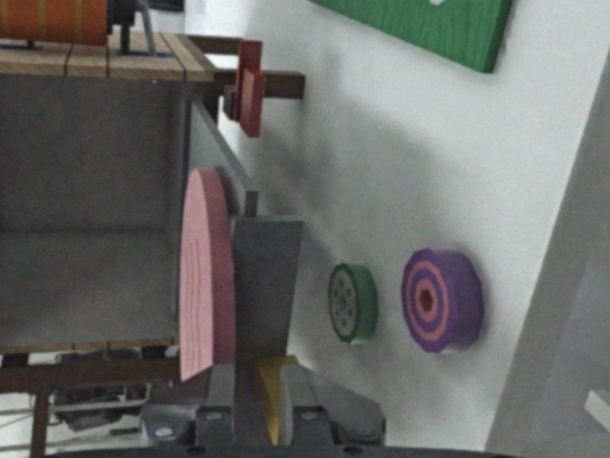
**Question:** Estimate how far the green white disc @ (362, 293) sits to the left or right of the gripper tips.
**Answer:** 4.7 cm to the right

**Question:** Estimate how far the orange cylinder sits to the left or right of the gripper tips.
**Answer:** 12.4 cm to the left

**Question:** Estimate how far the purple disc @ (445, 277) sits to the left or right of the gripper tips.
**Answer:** 5.9 cm to the right

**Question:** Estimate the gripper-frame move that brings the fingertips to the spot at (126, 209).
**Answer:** 10.8 cm to the left, 5.3 cm up, 35.3 cm forward

